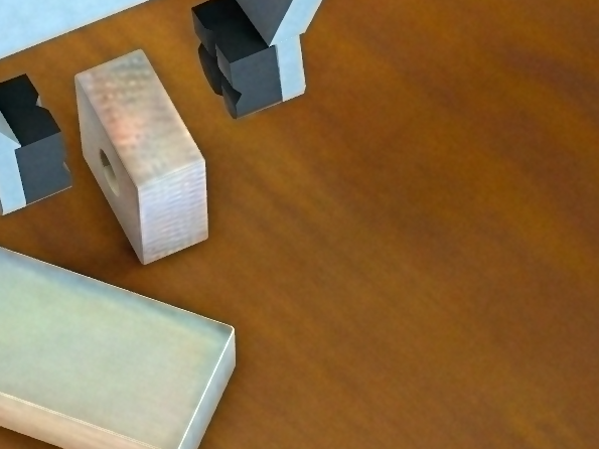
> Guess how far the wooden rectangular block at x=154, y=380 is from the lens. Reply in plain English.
Relative to the camera, the wooden rectangular block at x=154, y=380 sits at a depth of 555 mm.
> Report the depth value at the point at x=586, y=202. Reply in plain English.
From the lens, the point at x=586, y=202 is about 593 mm away.
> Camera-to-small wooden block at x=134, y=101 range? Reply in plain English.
The z-distance from the camera to the small wooden block at x=134, y=101 is 571 mm.
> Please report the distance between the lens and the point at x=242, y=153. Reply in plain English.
The point at x=242, y=153 is at a depth of 599 mm.
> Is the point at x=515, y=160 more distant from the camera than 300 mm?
Yes.
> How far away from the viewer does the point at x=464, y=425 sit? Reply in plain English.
The depth of the point at x=464, y=425 is 567 mm.
